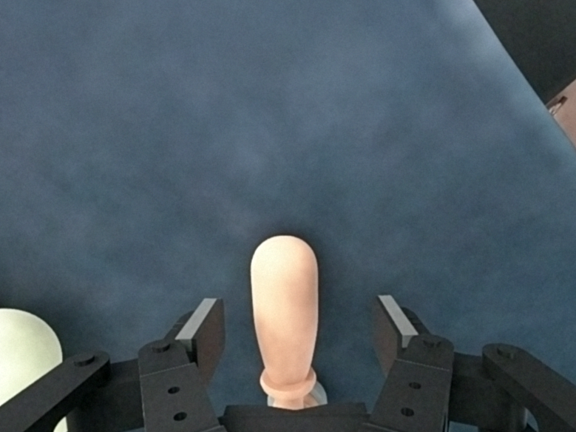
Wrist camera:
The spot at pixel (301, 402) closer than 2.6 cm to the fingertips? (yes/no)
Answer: No.
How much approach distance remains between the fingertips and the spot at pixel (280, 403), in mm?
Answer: Still 8 mm.
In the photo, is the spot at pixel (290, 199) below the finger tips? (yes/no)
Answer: No.
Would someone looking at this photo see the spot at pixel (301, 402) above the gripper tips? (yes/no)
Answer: No.
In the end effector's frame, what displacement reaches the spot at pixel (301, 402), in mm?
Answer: It's 1 mm to the right, 43 mm down and 10 mm forward in the gripper's frame.
